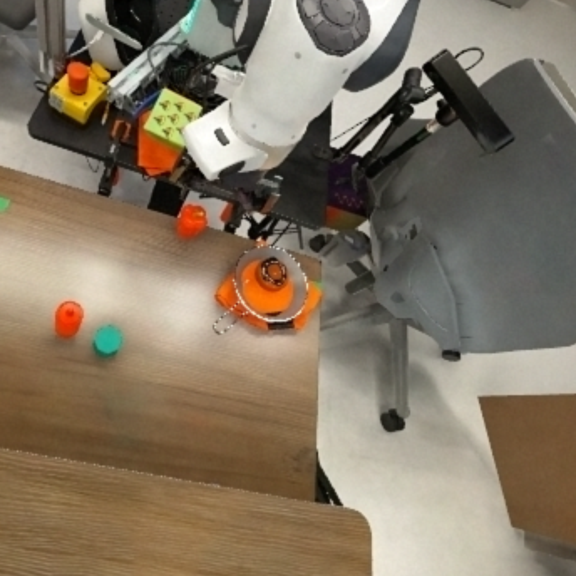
From the viewpoint of this photo, the yellow emergency stop box at (x=76, y=104) is 61.4 cm away.
The range from the camera to pixel (x=174, y=19) is 83.8 cm.
The range from the camera to the silver pan at (x=295, y=272) is 75.0 cm.
Taking depth into account, the orange cloth at (x=277, y=305) and the yellow emergency stop box at (x=76, y=104) are 49.4 cm apart.
